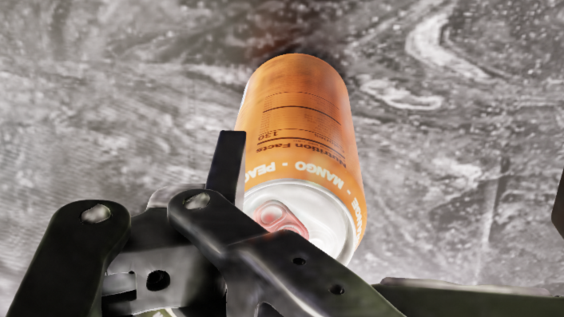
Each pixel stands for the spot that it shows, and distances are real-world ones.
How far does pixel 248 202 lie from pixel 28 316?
6.03 inches

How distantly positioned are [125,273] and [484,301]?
0.068 meters

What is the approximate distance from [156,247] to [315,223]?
13.0cm

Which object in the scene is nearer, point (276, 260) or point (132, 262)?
point (276, 260)

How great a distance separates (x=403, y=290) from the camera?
4.03 inches

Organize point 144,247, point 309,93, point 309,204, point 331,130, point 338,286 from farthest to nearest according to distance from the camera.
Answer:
point 309,93
point 331,130
point 309,204
point 144,247
point 338,286

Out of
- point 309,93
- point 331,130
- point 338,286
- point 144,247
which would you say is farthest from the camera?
point 309,93

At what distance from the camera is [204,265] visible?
12.1cm

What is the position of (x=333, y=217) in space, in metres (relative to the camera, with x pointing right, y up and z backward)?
(0.021, -0.024, -0.240)

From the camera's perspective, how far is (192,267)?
0.120m

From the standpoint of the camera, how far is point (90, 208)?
114 mm

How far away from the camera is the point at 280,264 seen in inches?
3.73

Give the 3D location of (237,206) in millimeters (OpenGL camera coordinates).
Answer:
(-11, -12, -153)

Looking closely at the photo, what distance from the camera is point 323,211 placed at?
238 millimetres

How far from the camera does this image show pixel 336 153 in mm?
251

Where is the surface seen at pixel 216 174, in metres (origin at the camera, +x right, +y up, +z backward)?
(-0.015, -0.004, -0.137)

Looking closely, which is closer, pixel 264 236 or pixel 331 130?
pixel 264 236

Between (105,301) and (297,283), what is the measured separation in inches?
1.92

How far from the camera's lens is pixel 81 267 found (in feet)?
0.324

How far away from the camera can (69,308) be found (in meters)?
0.091

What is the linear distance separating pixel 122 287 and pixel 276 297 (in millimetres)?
41

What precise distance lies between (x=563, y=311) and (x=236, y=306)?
5.5 centimetres
